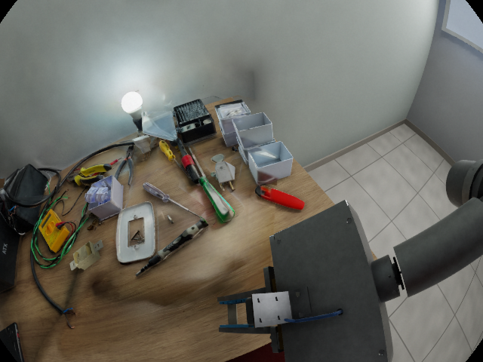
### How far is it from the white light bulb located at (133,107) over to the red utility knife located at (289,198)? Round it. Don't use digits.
forty-six centimetres

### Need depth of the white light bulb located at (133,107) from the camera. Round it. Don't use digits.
forty-six centimetres

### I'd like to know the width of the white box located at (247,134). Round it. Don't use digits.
seven centimetres

